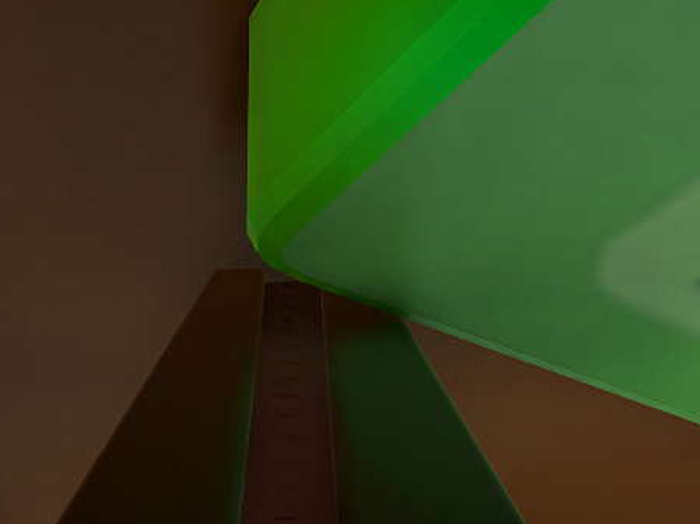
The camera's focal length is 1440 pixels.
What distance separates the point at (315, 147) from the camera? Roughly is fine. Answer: 9 cm
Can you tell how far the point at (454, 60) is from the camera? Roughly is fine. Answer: 8 cm
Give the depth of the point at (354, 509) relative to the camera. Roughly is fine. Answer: 7 cm
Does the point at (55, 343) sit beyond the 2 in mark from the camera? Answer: Yes
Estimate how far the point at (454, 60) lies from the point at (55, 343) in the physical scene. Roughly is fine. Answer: 8 cm
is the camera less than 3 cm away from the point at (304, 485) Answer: No
